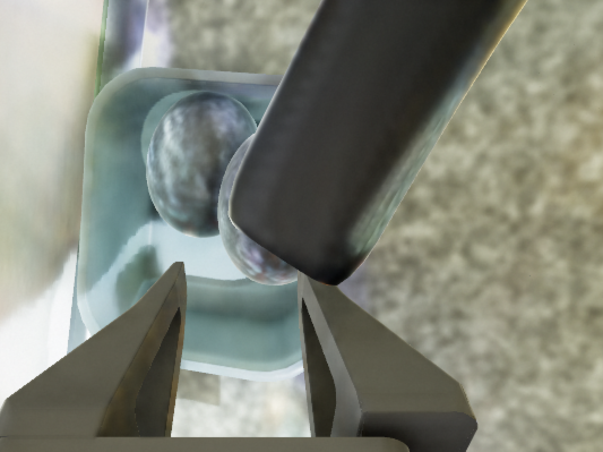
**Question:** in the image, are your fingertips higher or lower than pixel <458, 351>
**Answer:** higher

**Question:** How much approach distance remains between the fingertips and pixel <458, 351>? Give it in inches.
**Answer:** 0.7

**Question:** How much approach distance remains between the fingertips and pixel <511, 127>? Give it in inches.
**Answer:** 2.5

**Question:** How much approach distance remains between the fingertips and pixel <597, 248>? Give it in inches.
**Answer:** 1.3

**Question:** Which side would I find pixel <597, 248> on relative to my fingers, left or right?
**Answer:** right

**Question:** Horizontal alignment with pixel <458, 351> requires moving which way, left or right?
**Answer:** right

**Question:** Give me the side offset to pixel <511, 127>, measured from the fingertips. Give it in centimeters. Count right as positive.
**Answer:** 10.8

